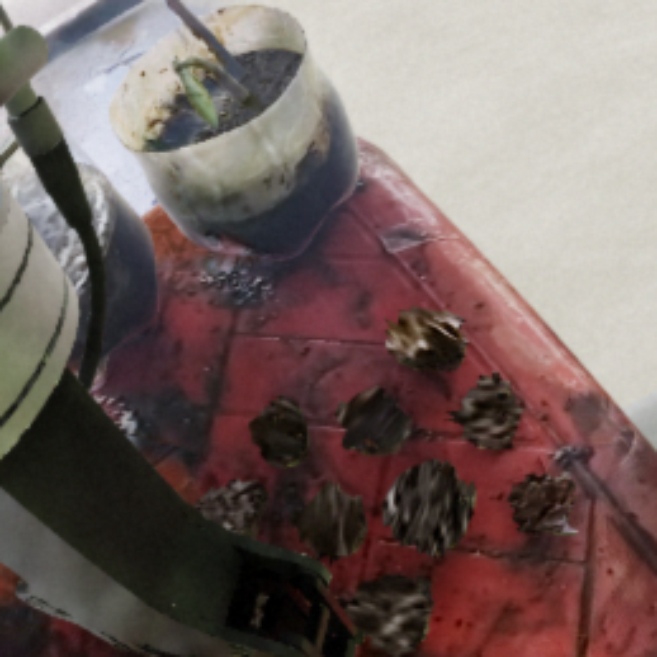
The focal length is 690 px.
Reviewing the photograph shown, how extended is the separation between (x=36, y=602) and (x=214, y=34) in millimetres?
279

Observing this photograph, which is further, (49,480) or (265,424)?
(265,424)

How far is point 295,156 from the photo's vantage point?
0.992 ft

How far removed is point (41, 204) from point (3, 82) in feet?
0.809

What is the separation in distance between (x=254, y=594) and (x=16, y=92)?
131 mm

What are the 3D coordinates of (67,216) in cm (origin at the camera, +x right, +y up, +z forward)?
(-5.8, 2.5, 14.5)

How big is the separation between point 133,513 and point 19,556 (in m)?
0.031

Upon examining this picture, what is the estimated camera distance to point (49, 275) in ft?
0.348

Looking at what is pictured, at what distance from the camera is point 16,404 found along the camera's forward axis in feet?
0.315

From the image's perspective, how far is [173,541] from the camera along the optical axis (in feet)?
0.462

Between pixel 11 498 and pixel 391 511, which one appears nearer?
pixel 11 498

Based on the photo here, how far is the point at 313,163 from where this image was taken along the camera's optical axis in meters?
0.310

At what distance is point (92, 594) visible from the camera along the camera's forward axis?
13.9 centimetres

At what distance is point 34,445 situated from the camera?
10.7 cm

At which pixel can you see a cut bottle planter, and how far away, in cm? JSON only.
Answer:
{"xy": [265, 100], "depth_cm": 32.5}

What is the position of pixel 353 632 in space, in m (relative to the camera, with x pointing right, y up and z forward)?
(0.005, -0.084, 0.179)

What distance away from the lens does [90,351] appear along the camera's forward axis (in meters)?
0.152
